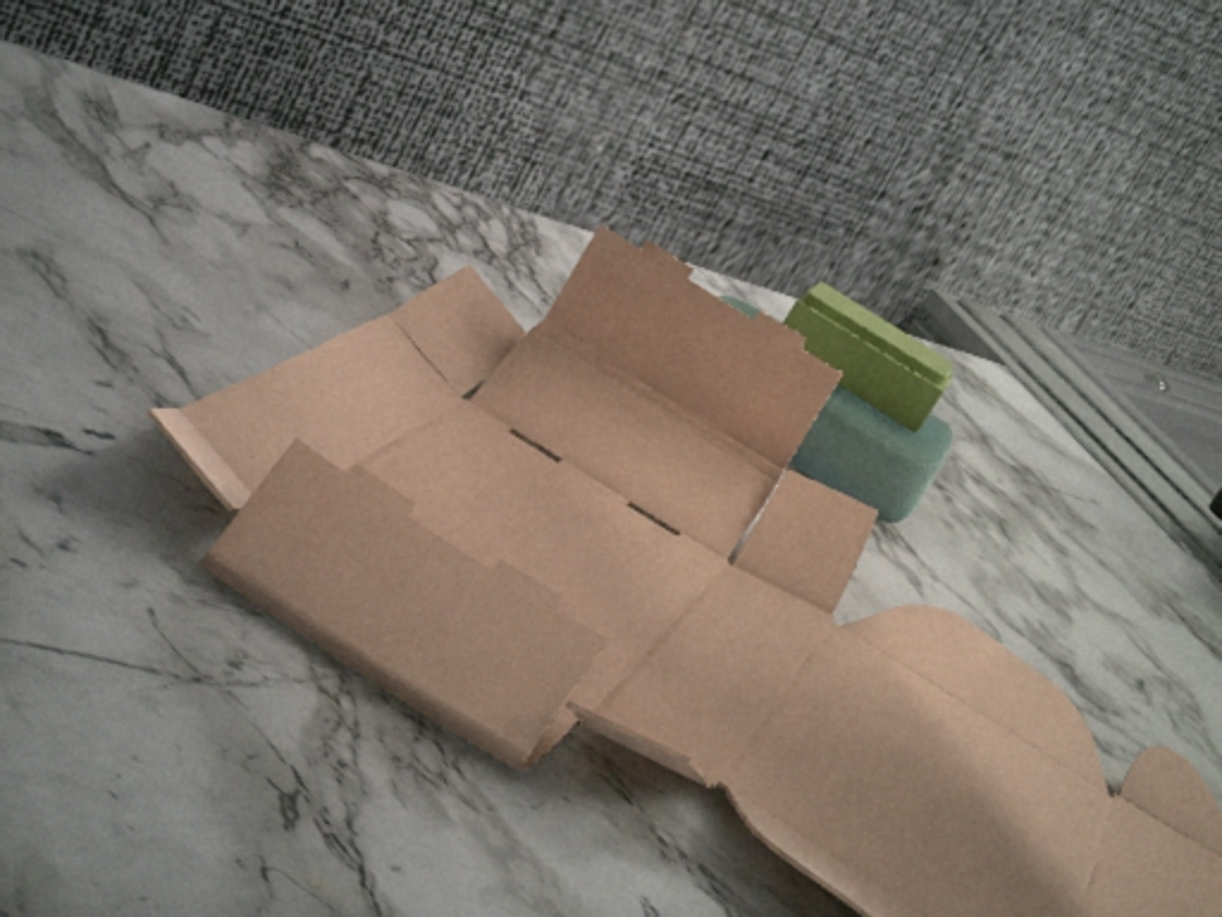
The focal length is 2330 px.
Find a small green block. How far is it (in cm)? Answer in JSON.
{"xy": [848, 340], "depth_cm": 84.9}
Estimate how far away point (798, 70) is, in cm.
107.0
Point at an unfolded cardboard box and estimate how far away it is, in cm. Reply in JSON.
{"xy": [946, 779], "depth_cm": 66.9}
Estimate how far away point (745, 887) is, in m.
0.577
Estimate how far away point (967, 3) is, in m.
1.084
